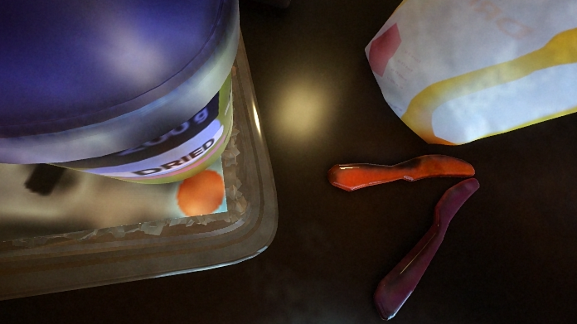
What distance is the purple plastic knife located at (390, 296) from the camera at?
~154 mm

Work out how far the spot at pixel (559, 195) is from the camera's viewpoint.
~246 mm

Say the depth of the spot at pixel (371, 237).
~171 mm

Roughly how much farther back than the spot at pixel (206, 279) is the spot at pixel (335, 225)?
~31 mm

